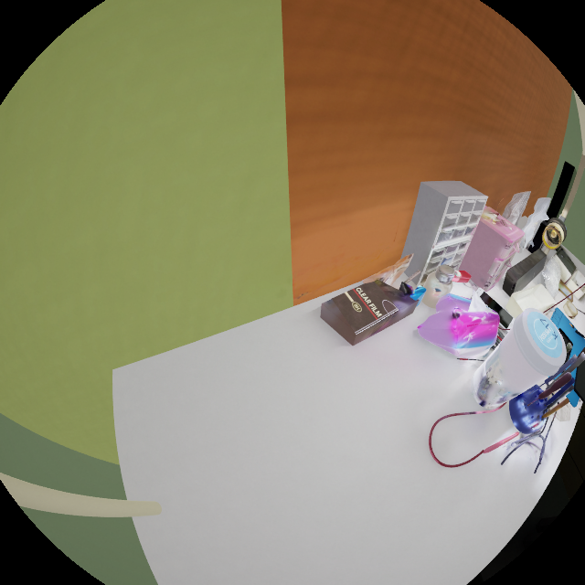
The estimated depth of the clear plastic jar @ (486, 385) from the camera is 27.6cm.
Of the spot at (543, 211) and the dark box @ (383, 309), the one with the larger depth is the spot at (543, 211).
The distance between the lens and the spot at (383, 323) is 40.2cm.
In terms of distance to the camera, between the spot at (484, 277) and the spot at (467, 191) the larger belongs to the spot at (484, 277).
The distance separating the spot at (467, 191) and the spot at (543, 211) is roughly 56.6cm.
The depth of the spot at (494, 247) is 42.1cm.
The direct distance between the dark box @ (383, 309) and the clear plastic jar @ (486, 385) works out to 23.2cm.
